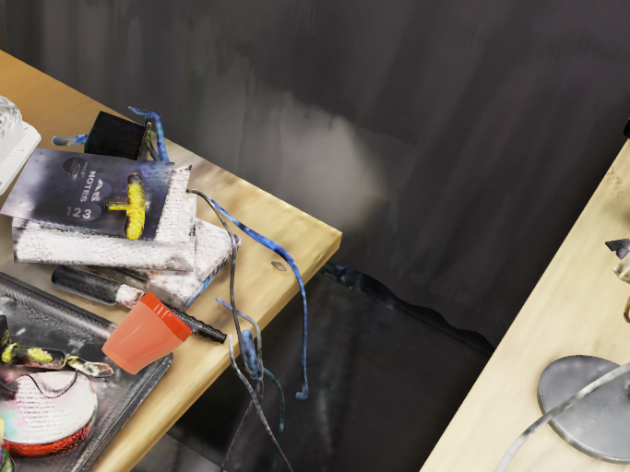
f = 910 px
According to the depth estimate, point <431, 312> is 2.20 m from the camera.
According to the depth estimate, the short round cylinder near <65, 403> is 0.95 m from the camera.
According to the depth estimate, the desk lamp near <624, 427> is 0.98 m from the camera.
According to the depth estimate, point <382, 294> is 2.22 m from the camera.
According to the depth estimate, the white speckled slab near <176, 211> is 1.18 m from the camera.
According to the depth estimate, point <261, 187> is 2.29 m from the camera.
